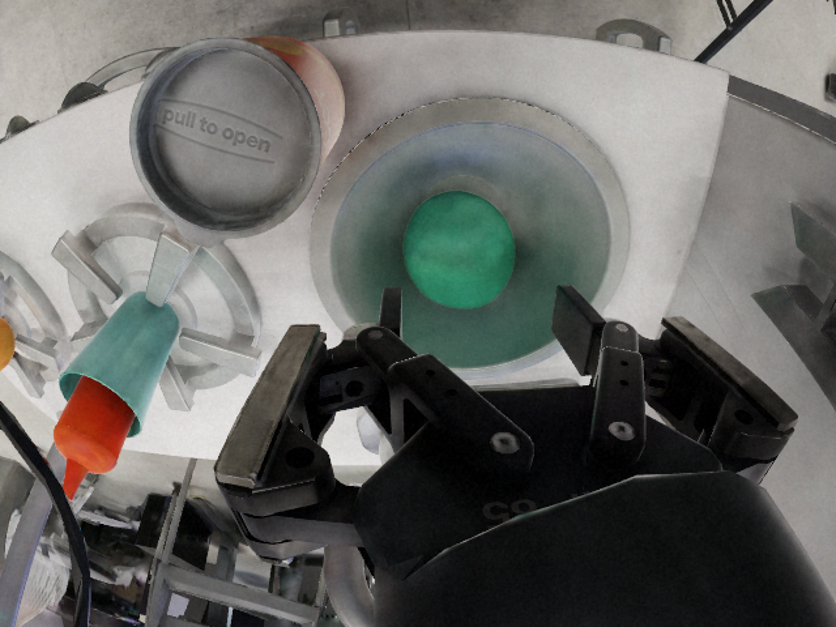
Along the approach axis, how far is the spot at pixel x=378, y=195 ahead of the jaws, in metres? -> 0.071 metres along the approach axis.
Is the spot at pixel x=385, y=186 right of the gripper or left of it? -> Hmm, left.
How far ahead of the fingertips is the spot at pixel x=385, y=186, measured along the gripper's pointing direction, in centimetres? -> I'd say 7.2 centimetres.
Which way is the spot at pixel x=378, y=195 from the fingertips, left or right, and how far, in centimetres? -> Looks like 4.5 centimetres left.
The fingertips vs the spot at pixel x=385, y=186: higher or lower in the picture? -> In the picture, the fingertips appear lower than the spot at pixel x=385, y=186.
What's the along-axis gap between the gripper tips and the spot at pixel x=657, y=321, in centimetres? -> That'd be 4.3 centimetres.
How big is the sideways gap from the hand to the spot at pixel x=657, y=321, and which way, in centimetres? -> Should be 12.9 centimetres right.
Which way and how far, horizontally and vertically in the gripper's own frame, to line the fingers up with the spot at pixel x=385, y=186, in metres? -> Shift 0.040 metres left and 0.037 metres up.
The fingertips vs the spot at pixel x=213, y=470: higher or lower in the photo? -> In the photo, the fingertips appear higher than the spot at pixel x=213, y=470.
